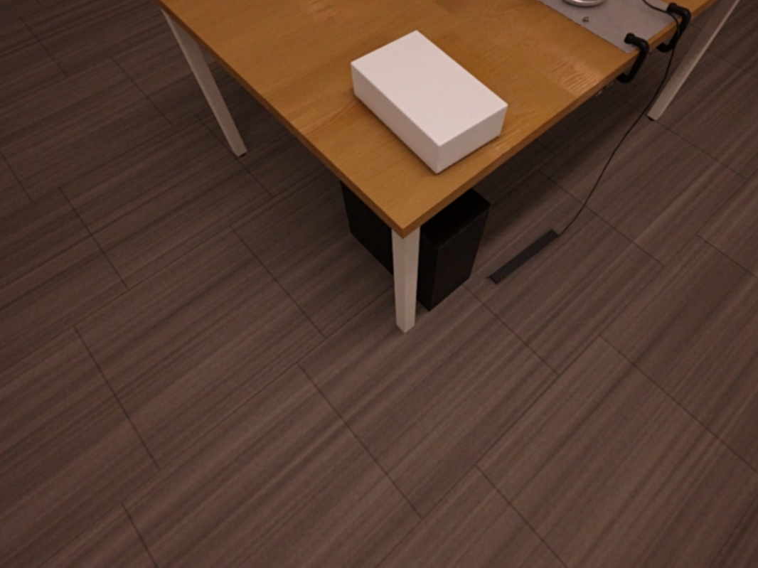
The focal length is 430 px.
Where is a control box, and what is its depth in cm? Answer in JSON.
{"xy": [460, 116], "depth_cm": 73.9}
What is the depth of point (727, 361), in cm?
139.2
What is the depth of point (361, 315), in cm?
144.9
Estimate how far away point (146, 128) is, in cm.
181.8
